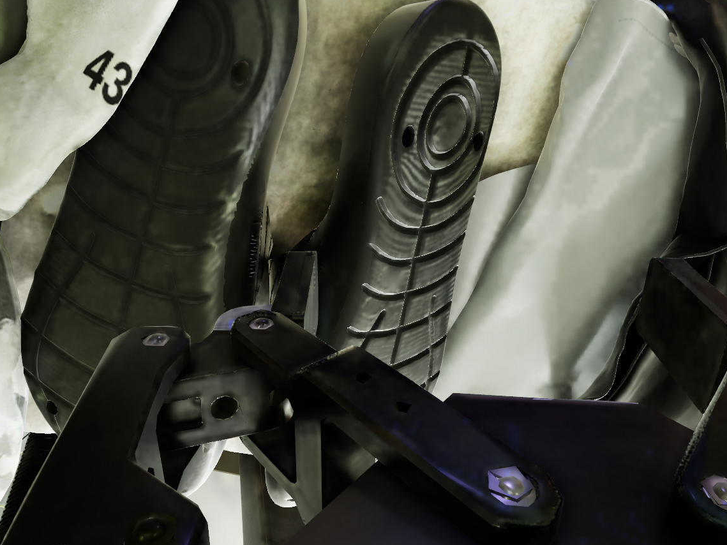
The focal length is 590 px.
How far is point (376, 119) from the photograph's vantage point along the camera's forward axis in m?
0.256

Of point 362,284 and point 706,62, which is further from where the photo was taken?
point 706,62

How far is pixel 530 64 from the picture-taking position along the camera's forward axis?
1.051 feet

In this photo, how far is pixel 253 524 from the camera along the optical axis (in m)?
1.249

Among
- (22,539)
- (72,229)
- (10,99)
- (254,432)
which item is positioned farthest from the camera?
(72,229)

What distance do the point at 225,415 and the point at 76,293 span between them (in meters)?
0.204

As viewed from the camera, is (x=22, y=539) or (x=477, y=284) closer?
(x=22, y=539)

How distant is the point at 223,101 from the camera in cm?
24.5

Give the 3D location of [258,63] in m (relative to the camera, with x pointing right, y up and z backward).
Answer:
(-0.042, 0.084, -0.239)

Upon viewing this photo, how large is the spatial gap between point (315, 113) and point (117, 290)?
0.435 feet

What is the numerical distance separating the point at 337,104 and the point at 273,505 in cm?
113.9

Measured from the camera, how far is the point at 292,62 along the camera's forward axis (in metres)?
0.240

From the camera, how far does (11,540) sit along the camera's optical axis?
0.066 meters

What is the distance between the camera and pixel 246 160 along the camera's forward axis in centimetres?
25.1

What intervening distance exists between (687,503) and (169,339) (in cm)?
8.2

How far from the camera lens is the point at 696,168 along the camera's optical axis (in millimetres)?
349

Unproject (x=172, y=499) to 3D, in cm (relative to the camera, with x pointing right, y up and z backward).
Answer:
(-2.3, -2.8, -7.1)

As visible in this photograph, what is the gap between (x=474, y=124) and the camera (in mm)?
298

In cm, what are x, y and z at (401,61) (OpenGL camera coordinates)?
(1.6, 8.9, -25.0)

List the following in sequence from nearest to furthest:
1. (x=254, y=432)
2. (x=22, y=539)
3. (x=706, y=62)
1. (x=22, y=539)
2. (x=254, y=432)
3. (x=706, y=62)

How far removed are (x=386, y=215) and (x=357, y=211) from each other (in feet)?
0.047

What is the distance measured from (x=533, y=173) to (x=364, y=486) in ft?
0.985

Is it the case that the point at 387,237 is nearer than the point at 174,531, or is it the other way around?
the point at 174,531
